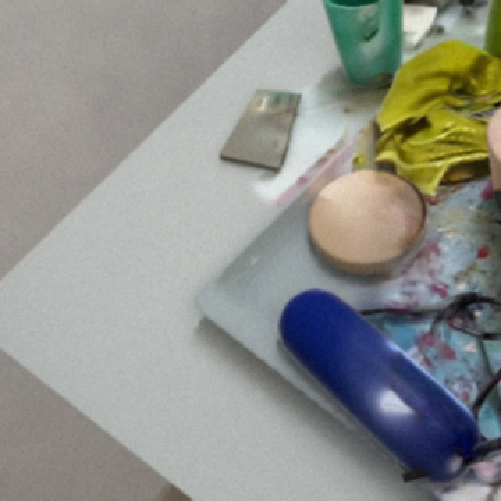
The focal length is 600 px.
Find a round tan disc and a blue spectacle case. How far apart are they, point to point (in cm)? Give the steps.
Round tan disc: at (344, 216), depth ~ 55.3 cm
Blue spectacle case: at (416, 441), depth ~ 39.6 cm
Offset across the image ~ 16.2 cm
Depth offset = 55.3 - 39.6 = 15.7 cm
Straight-line distance = sqrt(offset across the image**2 + depth offset**2) = sqrt(16.2**2 + 15.7**2) = 22.6 cm
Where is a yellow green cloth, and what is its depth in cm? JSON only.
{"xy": [418, 120], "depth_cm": 59.8}
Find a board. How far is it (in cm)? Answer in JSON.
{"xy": [260, 123], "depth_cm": 67.6}
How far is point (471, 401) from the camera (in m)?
0.46
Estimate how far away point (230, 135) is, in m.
0.67
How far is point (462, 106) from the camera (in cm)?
63.2
